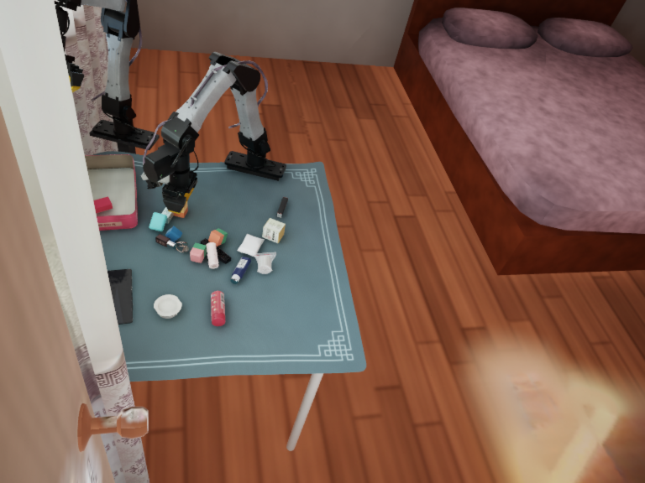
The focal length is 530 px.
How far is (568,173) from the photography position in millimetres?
2597

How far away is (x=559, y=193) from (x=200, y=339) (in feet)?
6.261

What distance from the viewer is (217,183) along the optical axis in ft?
5.642

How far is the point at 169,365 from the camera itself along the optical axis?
123.4cm

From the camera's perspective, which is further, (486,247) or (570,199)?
(486,247)

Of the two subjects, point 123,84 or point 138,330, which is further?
point 123,84

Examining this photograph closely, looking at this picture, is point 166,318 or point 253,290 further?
point 253,290

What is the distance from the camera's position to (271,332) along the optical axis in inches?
52.82

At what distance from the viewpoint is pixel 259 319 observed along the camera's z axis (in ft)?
4.476

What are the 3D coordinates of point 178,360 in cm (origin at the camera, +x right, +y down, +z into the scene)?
(-33.8, 28.1, 124.5)

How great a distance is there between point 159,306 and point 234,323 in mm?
190

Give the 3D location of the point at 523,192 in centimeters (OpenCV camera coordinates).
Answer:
(97.2, -23.7, 256.0)

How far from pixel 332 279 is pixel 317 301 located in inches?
3.72

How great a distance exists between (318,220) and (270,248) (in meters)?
0.203

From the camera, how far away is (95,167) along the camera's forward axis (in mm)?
1630

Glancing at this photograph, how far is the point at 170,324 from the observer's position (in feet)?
4.315

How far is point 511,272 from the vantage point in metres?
2.724
